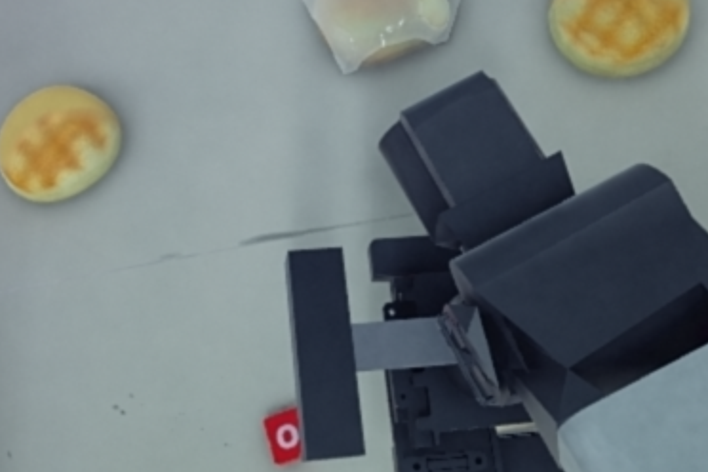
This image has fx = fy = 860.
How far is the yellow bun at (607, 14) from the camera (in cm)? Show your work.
Real size ≈ 9.6 cm
Edge pixels: (548, 14), (688, 14)
Size in the image = 688 − 548 = 140 px
Distance from the camera = focal length × real size ÷ size in the image = 860 × 9.6 ÷ 140 = 59.0 cm
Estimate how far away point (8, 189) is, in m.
0.69
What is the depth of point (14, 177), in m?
0.67
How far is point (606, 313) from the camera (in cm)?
23.7
